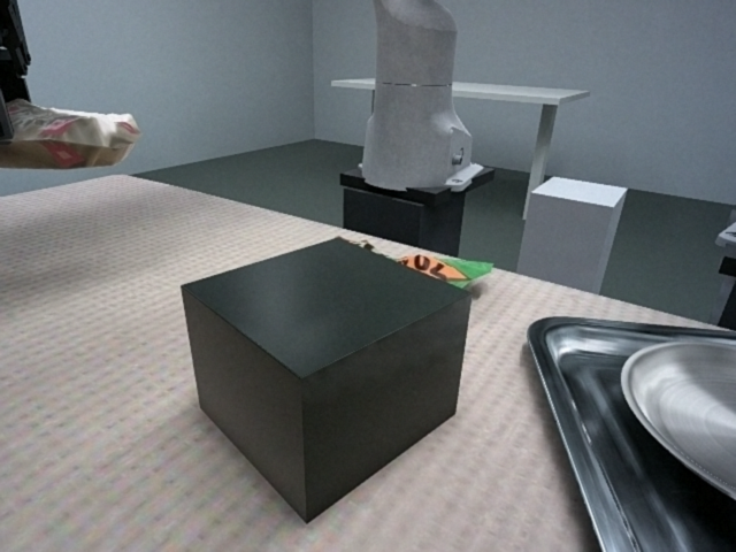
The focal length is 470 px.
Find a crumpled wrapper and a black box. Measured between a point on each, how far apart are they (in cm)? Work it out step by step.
Crumpled wrapper: at (45, 144), depth ≈ 32.8 cm
Black box: at (374, 383), depth ≈ 21.2 cm
Offset in the image plane ≈ 26.6 cm
Depth offset = 32.8 - 21.2 = 11.6 cm
Total distance = sqrt(offset in the image plane^2 + depth offset^2) = sqrt(26.6^2 + 11.6^2) = 29.0 cm
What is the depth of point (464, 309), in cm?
24.4
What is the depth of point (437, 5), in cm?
61.7
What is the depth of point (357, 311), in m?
0.22
